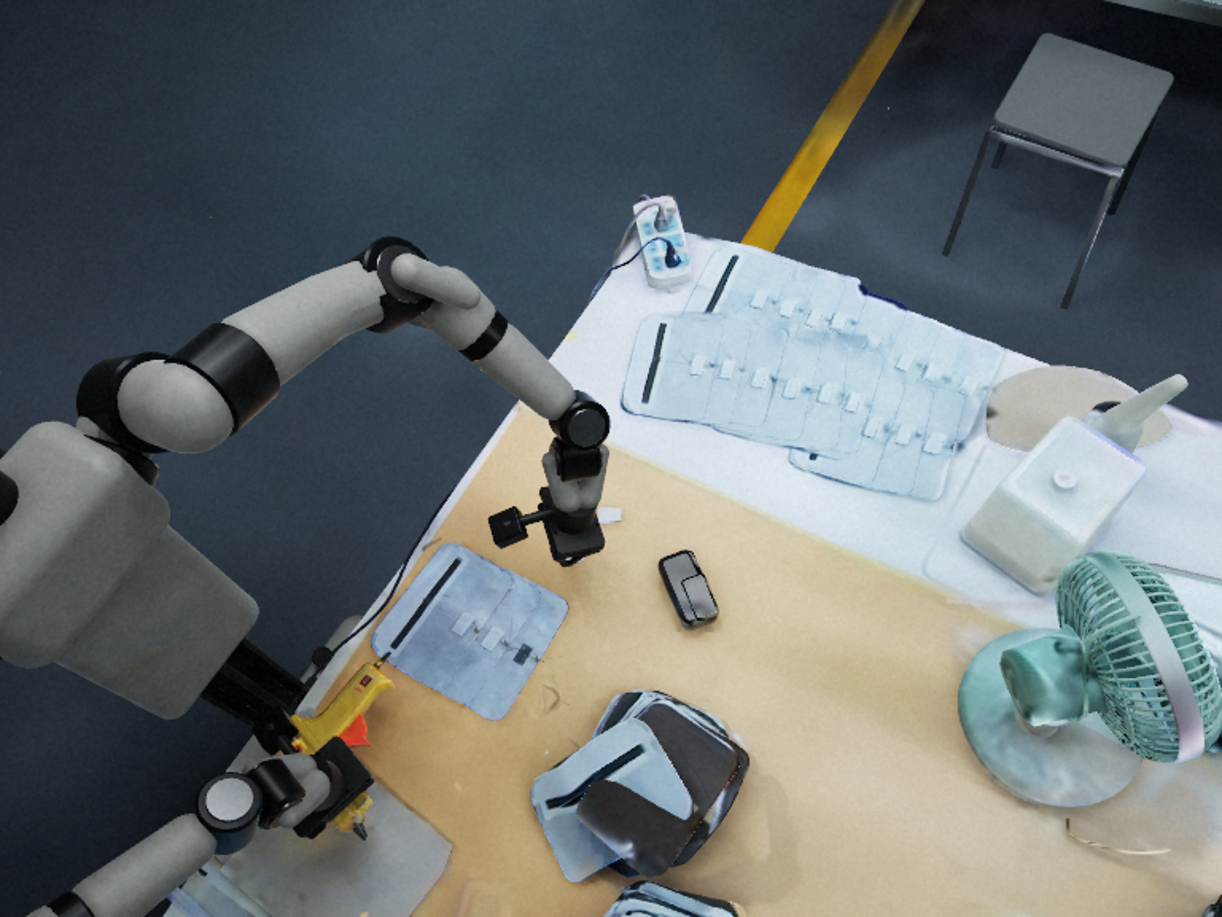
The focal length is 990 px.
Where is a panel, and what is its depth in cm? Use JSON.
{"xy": [605, 812], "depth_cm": 120.7}
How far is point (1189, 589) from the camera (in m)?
1.246
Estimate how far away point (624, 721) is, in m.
1.219
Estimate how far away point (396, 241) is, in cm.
104.2
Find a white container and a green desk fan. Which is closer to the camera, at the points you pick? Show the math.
White container: at (1012, 537), depth: about 127.7 cm
Green desk fan: at (1031, 699), depth: about 104.8 cm
Comparison: 104.8 < 127.7
Answer: green desk fan
